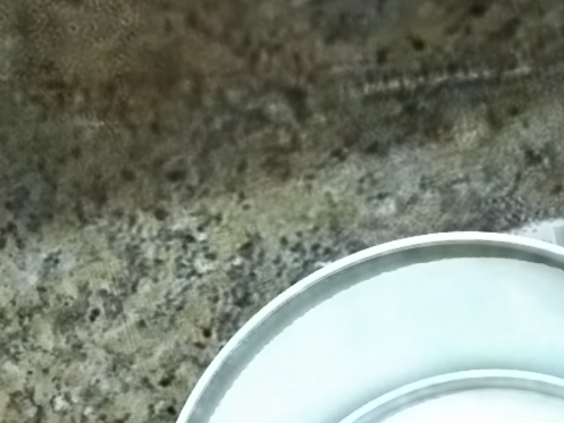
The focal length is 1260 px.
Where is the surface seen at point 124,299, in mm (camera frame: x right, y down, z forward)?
(-81, 46, 644)

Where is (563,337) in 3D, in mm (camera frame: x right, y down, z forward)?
(120, 54, 538)

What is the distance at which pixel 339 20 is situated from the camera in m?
0.639

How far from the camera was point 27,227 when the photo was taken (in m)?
0.633

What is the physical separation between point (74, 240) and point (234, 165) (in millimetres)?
90

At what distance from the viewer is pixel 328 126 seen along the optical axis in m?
0.646

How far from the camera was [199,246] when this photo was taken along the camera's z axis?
64.5cm

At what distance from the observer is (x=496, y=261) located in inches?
20.89

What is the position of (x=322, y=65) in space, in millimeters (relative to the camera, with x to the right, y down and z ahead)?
(21, -74, 641)

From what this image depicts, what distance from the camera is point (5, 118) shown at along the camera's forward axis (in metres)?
0.624

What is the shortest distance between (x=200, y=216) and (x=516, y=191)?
16.7 centimetres

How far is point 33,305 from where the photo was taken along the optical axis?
0.638m

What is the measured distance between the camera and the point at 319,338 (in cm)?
52.2

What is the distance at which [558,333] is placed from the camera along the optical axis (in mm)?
538
